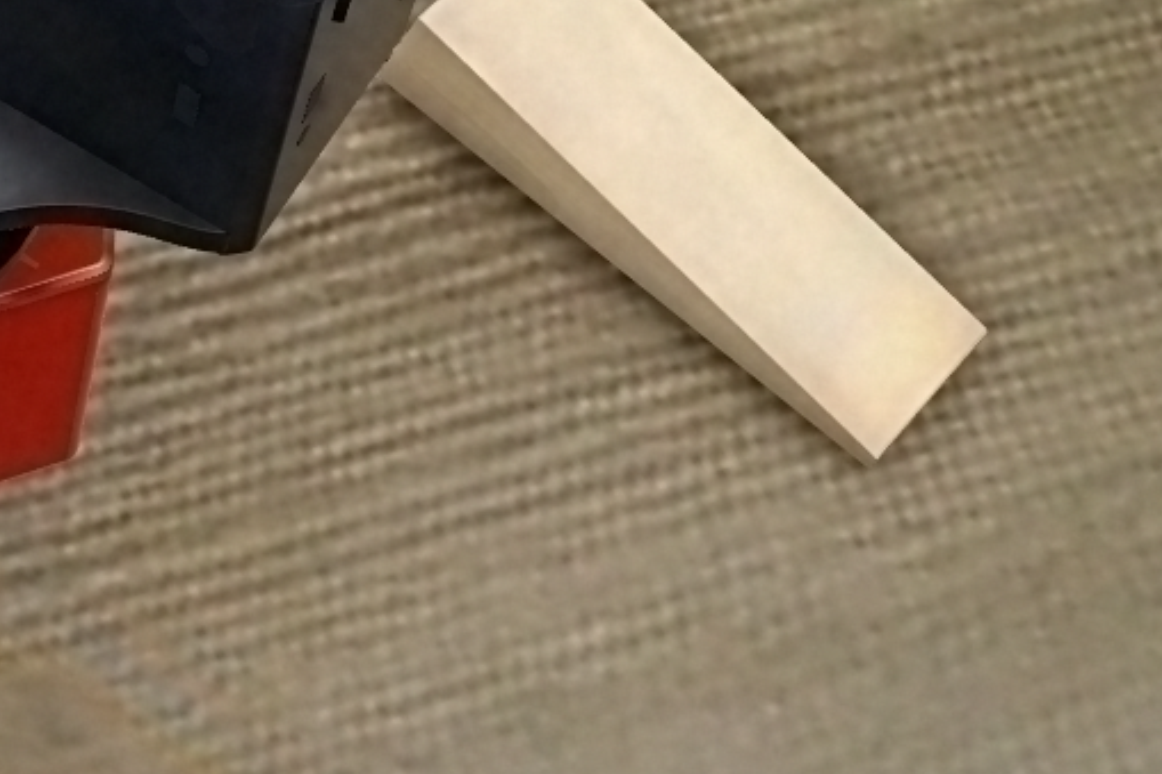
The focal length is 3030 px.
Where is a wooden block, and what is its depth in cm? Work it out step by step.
Location: (482, 51)
Endpoints: (621, 270), (757, 112)
Span in the image = √((757 - 621)² + (270 - 112)²) = 208 px
True span ≈ 3.1 cm
Distance = focal length × true span / span in the image = 3030 × 3.1 / 208 = 45.2 cm
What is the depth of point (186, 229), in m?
0.23
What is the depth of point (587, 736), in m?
0.40
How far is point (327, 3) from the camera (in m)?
0.21
